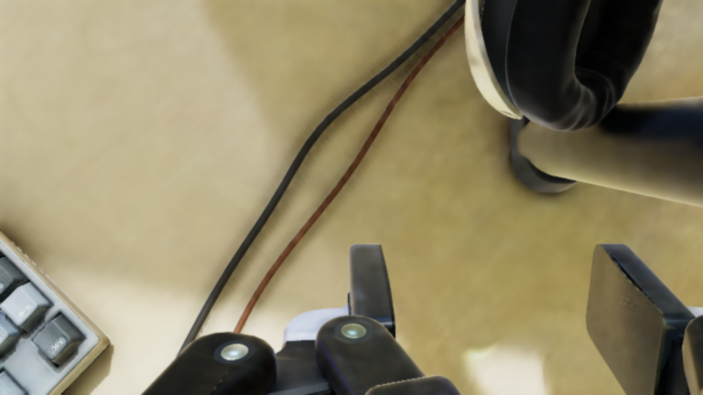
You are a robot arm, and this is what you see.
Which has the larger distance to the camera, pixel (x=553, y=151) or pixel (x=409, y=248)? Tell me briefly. That's pixel (x=409, y=248).
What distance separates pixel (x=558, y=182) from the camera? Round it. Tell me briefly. 0.41 meters, roughly.
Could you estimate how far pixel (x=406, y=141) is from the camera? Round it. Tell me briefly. 0.44 meters from the camera.
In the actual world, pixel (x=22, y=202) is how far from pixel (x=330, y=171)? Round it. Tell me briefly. I'd say 0.17 meters.
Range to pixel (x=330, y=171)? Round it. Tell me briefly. Depth: 0.43 meters.
